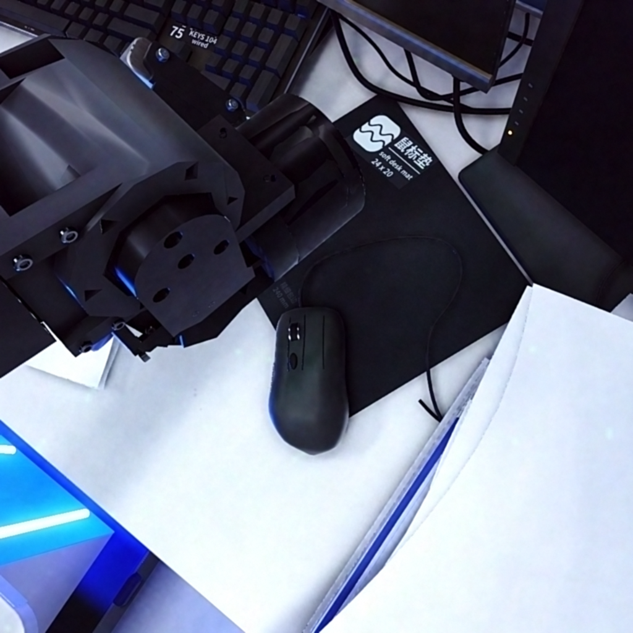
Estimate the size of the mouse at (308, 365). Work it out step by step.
Physical size ~ 12.2 cm
Endpoints: (308, 307), (308, 454)
Apparent size = 454 - 307 = 147 px
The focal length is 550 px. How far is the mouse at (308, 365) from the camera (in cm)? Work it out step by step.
Depth = focal length * physical size / apparent size = 550 * 12.2 / 147 = 45.6 cm
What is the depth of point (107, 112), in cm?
14.4
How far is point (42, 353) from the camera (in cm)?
51.7
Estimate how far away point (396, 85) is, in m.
0.522
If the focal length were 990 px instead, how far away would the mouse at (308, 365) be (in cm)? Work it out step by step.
Depth = focal length * physical size / apparent size = 990 * 12.2 / 147 = 82.2 cm
